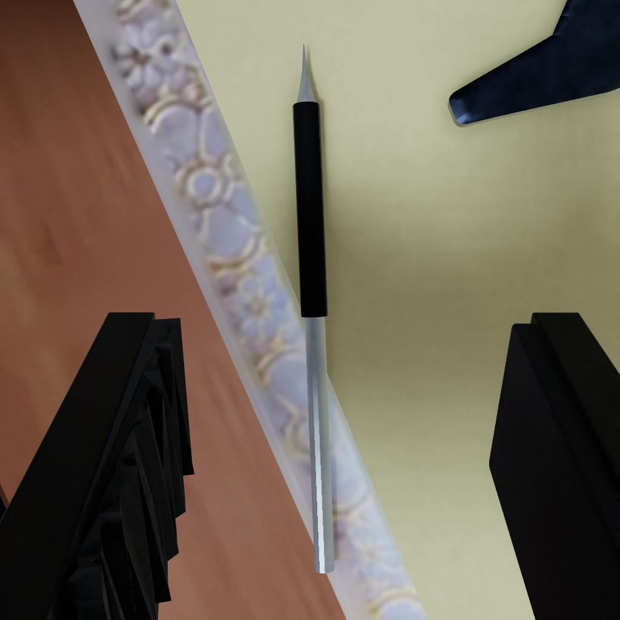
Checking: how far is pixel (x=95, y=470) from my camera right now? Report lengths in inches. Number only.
2.9
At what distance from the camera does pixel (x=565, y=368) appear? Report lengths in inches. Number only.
3.5
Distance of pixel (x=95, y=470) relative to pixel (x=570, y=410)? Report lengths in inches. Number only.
2.1
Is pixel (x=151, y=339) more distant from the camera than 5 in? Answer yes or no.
No
